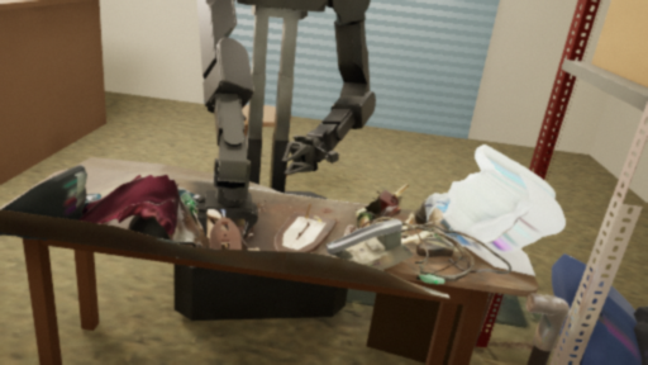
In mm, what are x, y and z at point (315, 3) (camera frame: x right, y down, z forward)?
(-24, -526, 1497)

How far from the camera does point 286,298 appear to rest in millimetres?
1737

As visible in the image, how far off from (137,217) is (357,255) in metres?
0.535

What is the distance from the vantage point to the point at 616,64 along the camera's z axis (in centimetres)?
123.0

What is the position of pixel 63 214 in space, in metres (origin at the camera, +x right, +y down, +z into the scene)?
(-0.573, 0.071, 1.123)

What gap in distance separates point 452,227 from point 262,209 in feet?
1.688

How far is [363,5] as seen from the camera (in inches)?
59.92

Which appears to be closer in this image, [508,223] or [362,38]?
[508,223]

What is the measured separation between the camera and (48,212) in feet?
3.688

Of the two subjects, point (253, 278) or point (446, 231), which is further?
point (253, 278)

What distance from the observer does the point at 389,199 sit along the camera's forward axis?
144.7 centimetres

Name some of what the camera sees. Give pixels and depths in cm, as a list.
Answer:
- maroon block (381, 205): 145.1 cm
- white slotted plate (301, 224): 134.5 cm
- maroon cloth (129, 199): 116.4 cm
- white plastic bag (503, 221): 123.0 cm

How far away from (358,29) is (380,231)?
71.6 centimetres

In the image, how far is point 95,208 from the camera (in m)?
1.158

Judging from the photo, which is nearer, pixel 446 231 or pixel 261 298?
pixel 446 231

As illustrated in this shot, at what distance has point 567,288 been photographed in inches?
68.23

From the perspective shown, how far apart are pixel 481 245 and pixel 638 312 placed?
0.811 meters

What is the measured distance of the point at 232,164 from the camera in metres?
1.067
